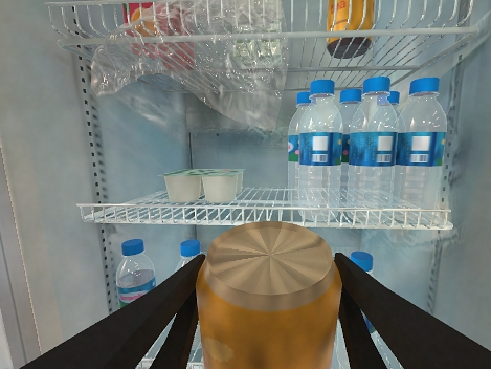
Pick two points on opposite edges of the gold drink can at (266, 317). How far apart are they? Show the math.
Actual span ≈ 5.1 cm
Edges: (199, 317), (338, 317)
Span in the image = 338 − 199 = 139 px
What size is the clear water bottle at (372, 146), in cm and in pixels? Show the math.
Actual span ≈ 13.5 cm
Edges: (369, 207), (376, 91)
Span in the image = √((376 − 369)² + (207 − 91)²) = 116 px
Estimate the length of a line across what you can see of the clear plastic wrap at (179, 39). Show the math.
Actual span ≈ 17.3 cm
Edges: (117, 27), (287, 61)
Span in the image = √((287 − 117)² + (61 − 27)²) = 173 px
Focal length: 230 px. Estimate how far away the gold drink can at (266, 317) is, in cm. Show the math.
Distance from the camera = focal length × actual span / span in the image = 230 × 5.1 / 139 = 8.4 cm
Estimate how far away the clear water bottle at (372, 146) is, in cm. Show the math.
Distance from the camera = focal length × actual span / span in the image = 230 × 13.5 / 116 = 26.8 cm
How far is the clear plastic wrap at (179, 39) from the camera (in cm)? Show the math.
Distance from the camera = focal length × actual span / span in the image = 230 × 17.3 / 173 = 23.0 cm
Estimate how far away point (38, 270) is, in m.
0.287
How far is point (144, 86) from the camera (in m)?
0.491
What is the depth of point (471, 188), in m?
0.279
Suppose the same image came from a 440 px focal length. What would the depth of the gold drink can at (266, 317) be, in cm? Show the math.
Distance from the camera = focal length × actual span / span in the image = 440 × 5.1 / 139 = 16.1 cm
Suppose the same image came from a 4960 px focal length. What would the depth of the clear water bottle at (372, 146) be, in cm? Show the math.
Distance from the camera = focal length × actual span / span in the image = 4960 × 13.5 / 116 = 577.2 cm
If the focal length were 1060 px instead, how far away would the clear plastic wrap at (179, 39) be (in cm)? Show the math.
Distance from the camera = focal length × actual span / span in the image = 1060 × 17.3 / 173 = 106.0 cm
